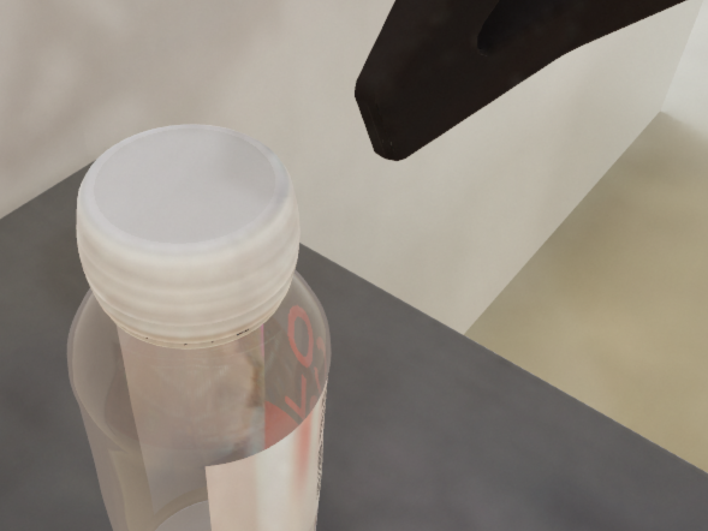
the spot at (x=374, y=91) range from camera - 9 cm.
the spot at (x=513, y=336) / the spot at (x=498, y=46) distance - 132 cm.
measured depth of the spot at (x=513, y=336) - 139 cm.
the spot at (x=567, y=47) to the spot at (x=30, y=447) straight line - 28 cm.
